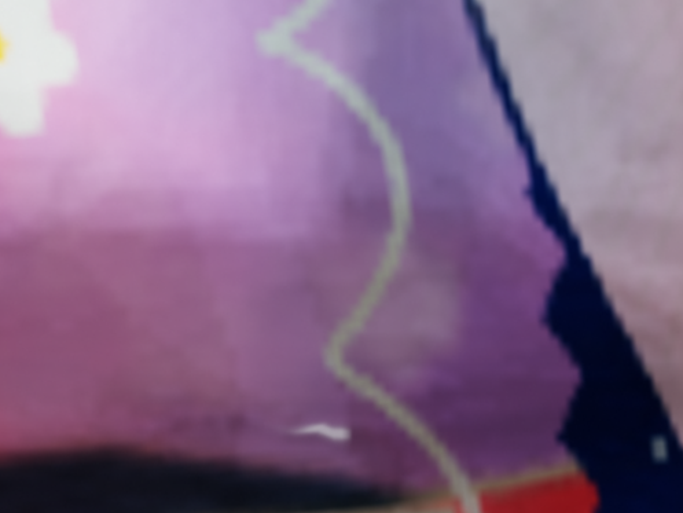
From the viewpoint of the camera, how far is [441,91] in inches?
1.97

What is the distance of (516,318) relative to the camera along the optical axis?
5.0cm

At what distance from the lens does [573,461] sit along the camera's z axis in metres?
0.051

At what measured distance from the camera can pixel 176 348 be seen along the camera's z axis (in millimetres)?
53

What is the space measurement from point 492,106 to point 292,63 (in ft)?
0.034

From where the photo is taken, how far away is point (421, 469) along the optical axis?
53mm

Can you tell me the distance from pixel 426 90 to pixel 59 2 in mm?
20

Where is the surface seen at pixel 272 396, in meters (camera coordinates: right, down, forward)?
(-0.004, 0.007, 0.053)

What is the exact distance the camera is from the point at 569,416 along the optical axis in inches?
2.01

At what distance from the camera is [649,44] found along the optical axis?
0.049 m

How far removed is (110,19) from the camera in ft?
0.173

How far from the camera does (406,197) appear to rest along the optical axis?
51mm

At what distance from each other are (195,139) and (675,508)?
0.031m

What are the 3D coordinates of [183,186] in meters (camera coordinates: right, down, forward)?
(-0.008, -0.004, 0.052)

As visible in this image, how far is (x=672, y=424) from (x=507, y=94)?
0.019 m

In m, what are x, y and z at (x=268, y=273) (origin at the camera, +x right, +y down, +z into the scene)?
(-0.004, 0.001, 0.052)
